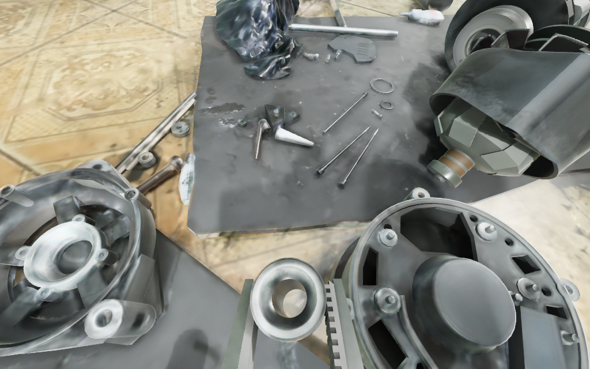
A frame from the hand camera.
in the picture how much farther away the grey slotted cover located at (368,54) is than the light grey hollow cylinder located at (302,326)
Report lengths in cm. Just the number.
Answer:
32.3
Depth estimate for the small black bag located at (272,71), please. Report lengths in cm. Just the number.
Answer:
35.8
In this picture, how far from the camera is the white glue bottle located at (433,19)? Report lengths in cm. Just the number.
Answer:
46.6
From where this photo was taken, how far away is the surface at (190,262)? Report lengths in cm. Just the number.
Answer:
21.7
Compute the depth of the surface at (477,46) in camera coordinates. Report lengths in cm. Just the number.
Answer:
24.8
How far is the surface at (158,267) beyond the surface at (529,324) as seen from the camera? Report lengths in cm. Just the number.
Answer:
8.7
